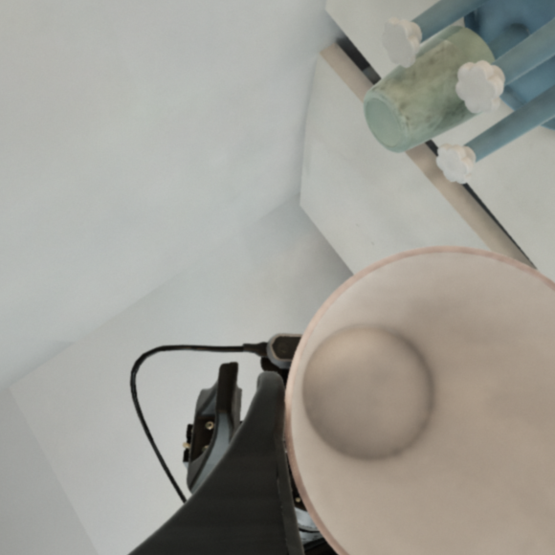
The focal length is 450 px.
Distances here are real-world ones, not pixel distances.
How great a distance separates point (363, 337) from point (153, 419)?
106.4 centimetres

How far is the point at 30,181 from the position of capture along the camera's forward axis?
52.2 cm

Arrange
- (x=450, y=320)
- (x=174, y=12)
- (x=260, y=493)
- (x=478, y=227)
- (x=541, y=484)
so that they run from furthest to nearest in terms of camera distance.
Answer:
1. (x=478, y=227)
2. (x=174, y=12)
3. (x=450, y=320)
4. (x=541, y=484)
5. (x=260, y=493)

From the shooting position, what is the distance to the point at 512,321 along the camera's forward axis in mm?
123

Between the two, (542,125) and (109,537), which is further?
(109,537)

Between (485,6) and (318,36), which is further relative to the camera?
(318,36)

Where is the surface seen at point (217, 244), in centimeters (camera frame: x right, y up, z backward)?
(-16.2, 8.9, -122.0)

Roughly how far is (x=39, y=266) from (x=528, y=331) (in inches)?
29.08

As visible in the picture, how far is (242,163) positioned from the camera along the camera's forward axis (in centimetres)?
85.8

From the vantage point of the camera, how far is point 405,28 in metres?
0.289

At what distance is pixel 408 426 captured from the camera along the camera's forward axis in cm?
17.4

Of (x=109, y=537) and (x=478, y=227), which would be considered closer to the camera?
(x=478, y=227)

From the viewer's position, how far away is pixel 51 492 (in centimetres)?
108.8

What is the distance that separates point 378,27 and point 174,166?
13.83 inches

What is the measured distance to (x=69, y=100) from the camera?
45.6 cm

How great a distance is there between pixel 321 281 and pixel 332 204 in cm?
25.6

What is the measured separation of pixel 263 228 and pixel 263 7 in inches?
29.68

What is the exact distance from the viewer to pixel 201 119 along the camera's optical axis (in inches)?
25.11

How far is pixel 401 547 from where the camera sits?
11.1 centimetres

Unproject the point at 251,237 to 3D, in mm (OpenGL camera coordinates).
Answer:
(-73, 110, -1246)

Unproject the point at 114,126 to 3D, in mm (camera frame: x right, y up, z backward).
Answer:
(-193, 179, -534)

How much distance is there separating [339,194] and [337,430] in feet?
2.706

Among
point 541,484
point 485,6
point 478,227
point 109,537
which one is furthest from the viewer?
point 109,537
